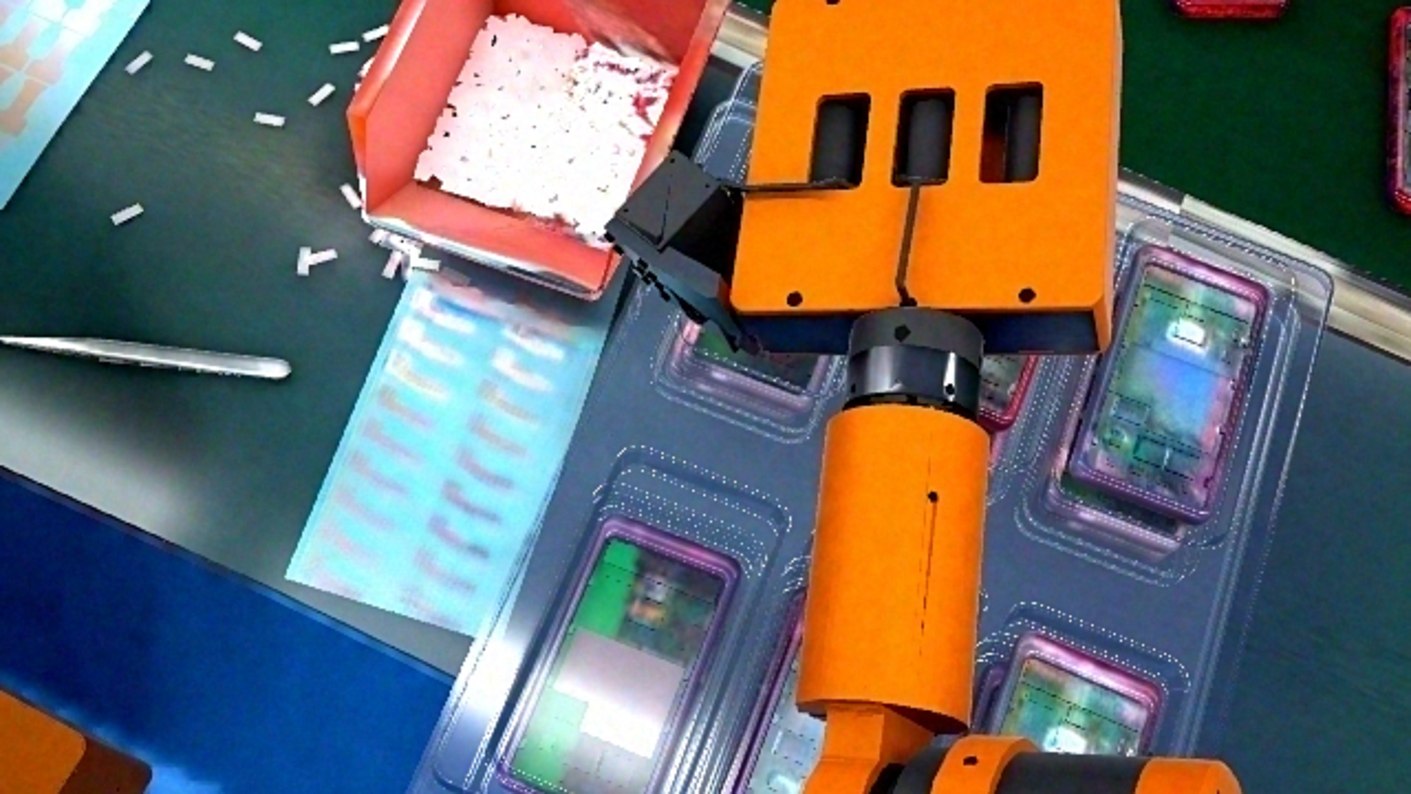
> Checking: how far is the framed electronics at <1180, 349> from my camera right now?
65.5 cm
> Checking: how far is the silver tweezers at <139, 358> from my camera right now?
65.6 cm
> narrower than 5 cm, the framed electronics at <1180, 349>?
no
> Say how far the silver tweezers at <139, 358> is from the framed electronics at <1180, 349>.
46.9 cm
